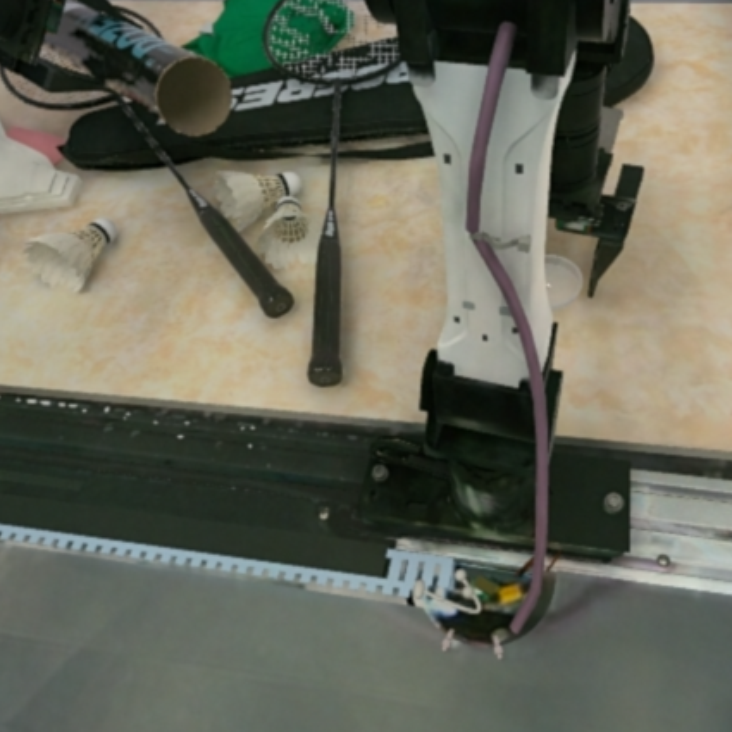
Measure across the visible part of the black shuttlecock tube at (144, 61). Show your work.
Actual size ≈ 6.2 cm
Edge pixels: (124, 96), (158, 38)
Apparent size = √((158 - 124)² + (96 - 38)²) = 67 px
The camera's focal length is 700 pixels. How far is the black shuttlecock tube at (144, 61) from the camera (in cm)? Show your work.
Distance from the camera = focal length × actual size / apparent size = 700 × 6.2 / 67 = 64.8 cm
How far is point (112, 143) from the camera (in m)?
0.828
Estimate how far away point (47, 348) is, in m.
0.677
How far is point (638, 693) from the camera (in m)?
0.457
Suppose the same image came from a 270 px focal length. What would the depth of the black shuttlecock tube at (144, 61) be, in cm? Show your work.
Distance from the camera = focal length × actual size / apparent size = 270 × 6.2 / 67 = 25.0 cm
